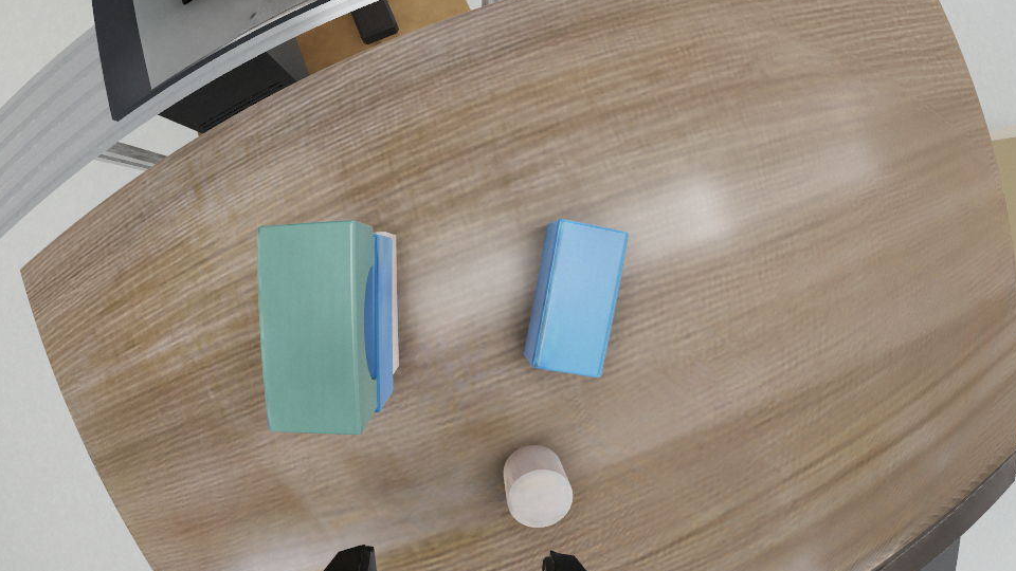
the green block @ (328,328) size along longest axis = 6.1 centimetres
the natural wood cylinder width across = 2.7 centimetres
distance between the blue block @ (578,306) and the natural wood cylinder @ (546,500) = 8.4 centimetres
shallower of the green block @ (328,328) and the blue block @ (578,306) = the green block
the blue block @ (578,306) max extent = 6.0 centimetres
